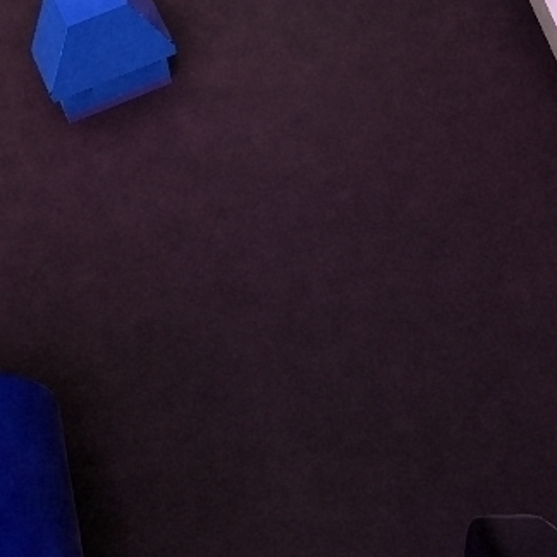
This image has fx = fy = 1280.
The difference in camera distance, the point at (219, 54) minus the point at (128, 489), is 3 centimeters.
From the viewpoint of this photo, the point at (514, 418) is 19 centimeters away.
The range from the camera to the point at (201, 184) is 21 centimeters.
The camera depth at the small blue block at (91, 54) is 20 centimeters.
The point at (509, 403) is at a depth of 19 centimeters.
The distance from the camera to the point at (399, 184) is 20 centimeters.
The camera is separated from the point at (492, 159) by 21 centimeters.
Going straight from the small blue block at (91, 54) to the point at (219, 54) covers 3 centimeters.
